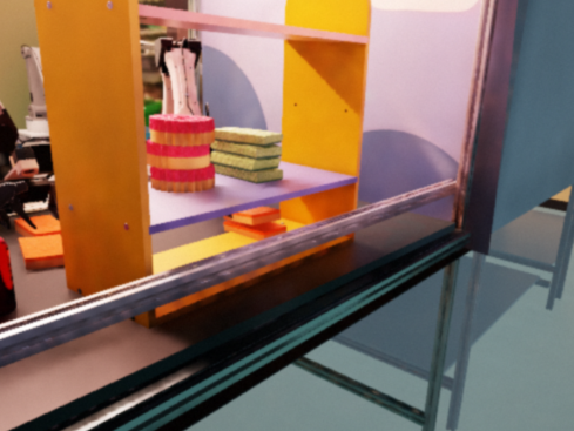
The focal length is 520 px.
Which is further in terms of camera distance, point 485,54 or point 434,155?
point 434,155

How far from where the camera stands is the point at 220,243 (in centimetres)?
101.5

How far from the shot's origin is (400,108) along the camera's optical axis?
137.7 cm

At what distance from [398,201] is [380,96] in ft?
1.504

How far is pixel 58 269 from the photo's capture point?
90.7cm

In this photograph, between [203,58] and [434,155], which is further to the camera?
[203,58]

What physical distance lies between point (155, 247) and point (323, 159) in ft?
1.240

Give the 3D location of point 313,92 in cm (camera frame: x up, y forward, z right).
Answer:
(25.1, 106.9, 5.8)

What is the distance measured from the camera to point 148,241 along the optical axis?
68.5 centimetres

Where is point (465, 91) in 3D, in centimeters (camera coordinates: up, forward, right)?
(30.6, 124.9, 44.0)

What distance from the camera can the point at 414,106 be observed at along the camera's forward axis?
1.348 meters

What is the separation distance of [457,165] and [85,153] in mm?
908

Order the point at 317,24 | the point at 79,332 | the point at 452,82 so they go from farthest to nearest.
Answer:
the point at 452,82
the point at 317,24
the point at 79,332

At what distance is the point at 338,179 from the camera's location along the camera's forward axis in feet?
3.324

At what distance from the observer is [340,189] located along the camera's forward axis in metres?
1.073

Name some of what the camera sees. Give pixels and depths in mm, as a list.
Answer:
- round sponge [182, 177]: 845 mm
- green cleaning sponge [237, 148]: 951 mm
- yellow shelf [82, 133]: 715 mm

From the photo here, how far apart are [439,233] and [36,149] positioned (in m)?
0.922

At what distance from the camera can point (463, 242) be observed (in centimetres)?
124.5
